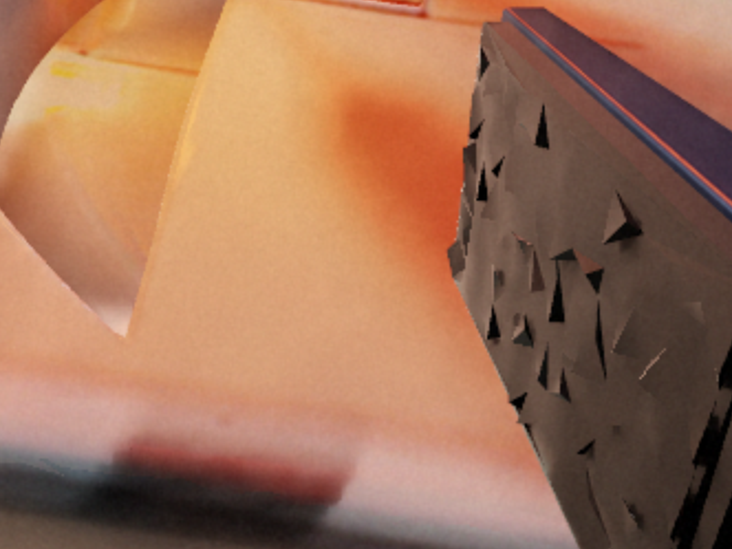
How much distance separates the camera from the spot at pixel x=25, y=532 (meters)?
0.107 m
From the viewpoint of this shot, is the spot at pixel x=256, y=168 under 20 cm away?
yes
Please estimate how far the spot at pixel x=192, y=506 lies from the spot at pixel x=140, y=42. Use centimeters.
13.9 cm
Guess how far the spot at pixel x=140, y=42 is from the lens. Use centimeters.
21.3 cm
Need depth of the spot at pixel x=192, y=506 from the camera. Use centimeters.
10.2 cm
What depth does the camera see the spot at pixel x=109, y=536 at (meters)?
0.106 m
